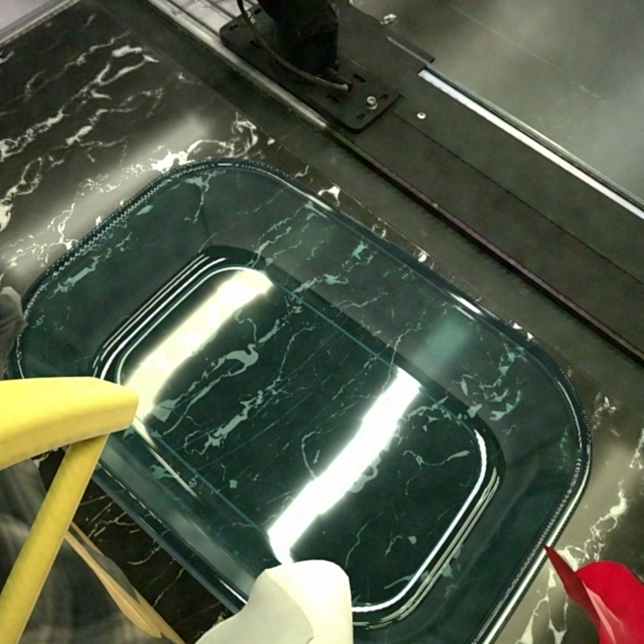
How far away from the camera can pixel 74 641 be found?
30.1 cm

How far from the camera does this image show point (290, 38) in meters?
0.570

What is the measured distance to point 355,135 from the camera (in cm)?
59.6

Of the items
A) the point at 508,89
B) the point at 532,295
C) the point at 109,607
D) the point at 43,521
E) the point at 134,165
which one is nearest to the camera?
the point at 43,521

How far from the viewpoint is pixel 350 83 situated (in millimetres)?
590

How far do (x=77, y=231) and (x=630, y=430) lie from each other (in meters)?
0.495

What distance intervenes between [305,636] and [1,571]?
0.483ft

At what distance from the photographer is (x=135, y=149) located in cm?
58.6

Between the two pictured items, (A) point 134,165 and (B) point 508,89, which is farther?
(B) point 508,89

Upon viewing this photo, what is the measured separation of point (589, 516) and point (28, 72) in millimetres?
665

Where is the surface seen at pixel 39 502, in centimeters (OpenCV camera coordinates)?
(-18.0, 11.5, 38.8)

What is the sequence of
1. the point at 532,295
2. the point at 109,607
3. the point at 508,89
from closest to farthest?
the point at 109,607 → the point at 532,295 → the point at 508,89

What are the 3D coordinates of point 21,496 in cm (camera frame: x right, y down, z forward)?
(-16.7, 9.7, 33.8)

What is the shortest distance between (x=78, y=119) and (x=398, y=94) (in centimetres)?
31.9

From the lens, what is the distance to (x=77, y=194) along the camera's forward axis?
562 millimetres

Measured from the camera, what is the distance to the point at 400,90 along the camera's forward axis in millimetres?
619

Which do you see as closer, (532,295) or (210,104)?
(532,295)

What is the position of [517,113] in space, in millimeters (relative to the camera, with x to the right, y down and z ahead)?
(198, -210, 613)

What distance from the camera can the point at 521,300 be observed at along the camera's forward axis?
21.11 inches

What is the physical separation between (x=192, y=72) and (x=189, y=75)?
1.9 centimetres

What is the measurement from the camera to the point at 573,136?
602mm

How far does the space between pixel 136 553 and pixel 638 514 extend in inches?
14.40

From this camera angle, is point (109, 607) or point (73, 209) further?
point (73, 209)
